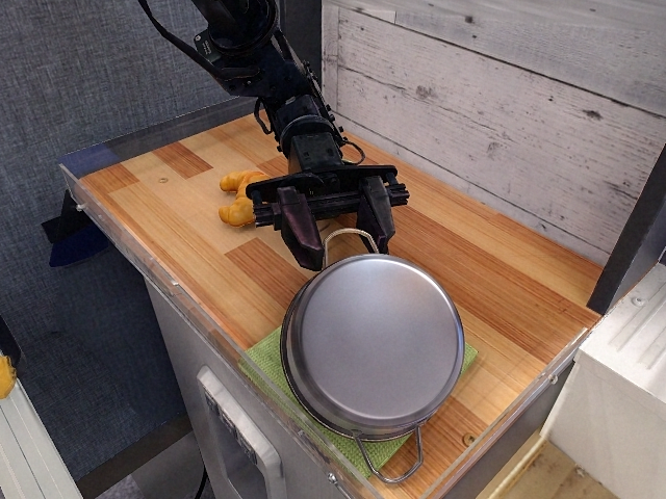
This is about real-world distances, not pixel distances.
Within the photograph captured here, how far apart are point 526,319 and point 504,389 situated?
5.9cm

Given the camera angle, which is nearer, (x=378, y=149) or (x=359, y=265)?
(x=359, y=265)

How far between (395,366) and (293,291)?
122 millimetres

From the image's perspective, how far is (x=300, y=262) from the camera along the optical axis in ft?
1.005

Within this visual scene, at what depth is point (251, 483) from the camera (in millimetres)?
552

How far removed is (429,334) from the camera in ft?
0.853

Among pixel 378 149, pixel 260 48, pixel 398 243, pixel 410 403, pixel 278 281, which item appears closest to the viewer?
pixel 410 403

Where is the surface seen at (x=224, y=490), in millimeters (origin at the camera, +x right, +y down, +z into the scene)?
(-143, 317, 686)

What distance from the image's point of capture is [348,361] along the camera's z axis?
25.0cm

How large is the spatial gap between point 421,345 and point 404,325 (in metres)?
0.013

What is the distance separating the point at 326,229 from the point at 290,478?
0.190 meters

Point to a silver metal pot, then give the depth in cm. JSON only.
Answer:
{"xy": [381, 353], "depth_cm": 25.3}

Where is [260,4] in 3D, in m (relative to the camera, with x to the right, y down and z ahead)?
(-0.045, -0.153, 0.327)

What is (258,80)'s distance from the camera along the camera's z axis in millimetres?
361

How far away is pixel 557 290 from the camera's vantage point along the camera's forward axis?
359mm

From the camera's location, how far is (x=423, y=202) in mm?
436

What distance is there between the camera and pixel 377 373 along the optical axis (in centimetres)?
24.9

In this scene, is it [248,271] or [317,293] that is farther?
[248,271]
